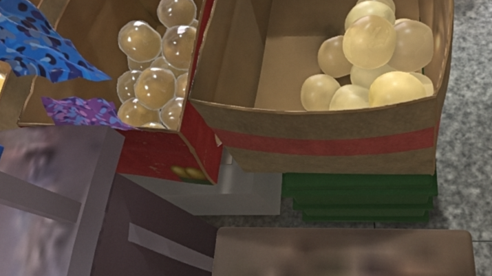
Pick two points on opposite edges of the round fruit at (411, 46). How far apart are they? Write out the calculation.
Actual size: about 6.1 cm
Opposite edges: (395, 44), (433, 50)
Size in the image = sqrt((433 - 395)^2 + (50 - 44)^2) = 38 px
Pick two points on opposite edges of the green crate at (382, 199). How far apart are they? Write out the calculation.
Actual size: about 28.7 cm
Opposite edges: (293, 202), (437, 190)
Size in the image = sqrt((437 - 293)^2 + (202 - 190)^2) = 144 px
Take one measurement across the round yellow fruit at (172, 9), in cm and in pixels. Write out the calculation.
Actual size: about 8.0 cm
Opposite edges: (157, 11), (196, 6)
Size in the image = sqrt((196 - 157)^2 + (11 - 6)^2) = 39 px
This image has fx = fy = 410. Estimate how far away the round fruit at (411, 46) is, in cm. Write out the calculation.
Distance from the camera = focal length * actual size / size in the image = 410 * 6.1 / 38 = 65.8 cm
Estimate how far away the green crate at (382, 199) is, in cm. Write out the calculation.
Distance from the camera = focal length * actual size / size in the image = 410 * 28.7 / 144 = 81.7 cm
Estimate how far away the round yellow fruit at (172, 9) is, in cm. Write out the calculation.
Distance from the camera = focal length * actual size / size in the image = 410 * 8.0 / 39 = 84.1 cm
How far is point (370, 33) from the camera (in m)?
0.629
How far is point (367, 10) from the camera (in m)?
0.706
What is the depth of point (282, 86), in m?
0.811
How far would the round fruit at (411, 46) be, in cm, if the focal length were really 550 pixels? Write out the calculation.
Distance from the camera = focal length * actual size / size in the image = 550 * 6.1 / 38 = 88.3 cm
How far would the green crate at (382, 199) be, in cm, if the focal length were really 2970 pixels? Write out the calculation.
Distance from the camera = focal length * actual size / size in the image = 2970 * 28.7 / 144 = 591.9 cm
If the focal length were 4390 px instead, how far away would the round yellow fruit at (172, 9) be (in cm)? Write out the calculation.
Distance from the camera = focal length * actual size / size in the image = 4390 * 8.0 / 39 = 900.5 cm
